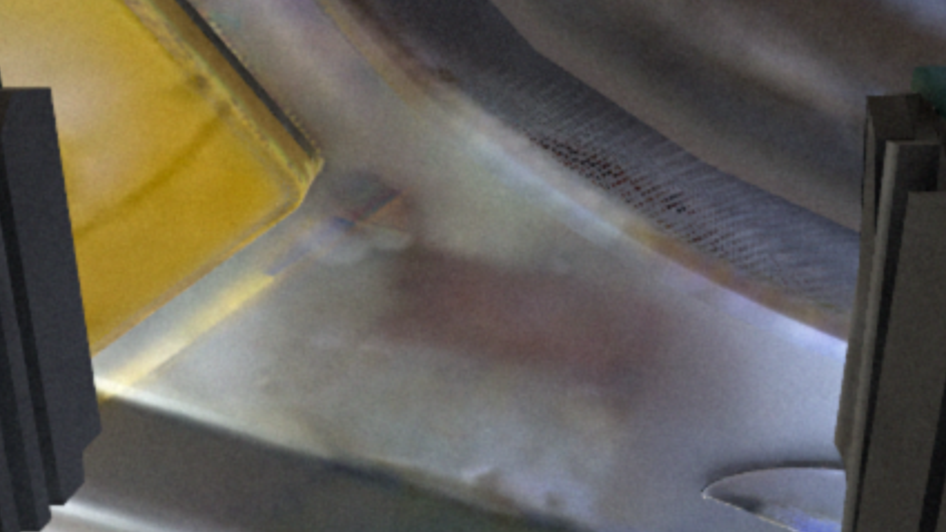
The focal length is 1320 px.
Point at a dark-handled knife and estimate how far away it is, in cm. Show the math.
Pixel: (769, 490)
Opposite edges: (776, 523), (799, 465)
Size in the image = √((799 − 776)² + (523 − 465)²) = 62 px
Physical size ≈ 1.2 cm
Distance = focal length × physical size / size in the image = 1320 × 1.2 / 62 = 25.5 cm
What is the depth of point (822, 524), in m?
0.243
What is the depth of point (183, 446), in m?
0.242
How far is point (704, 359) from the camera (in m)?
0.236
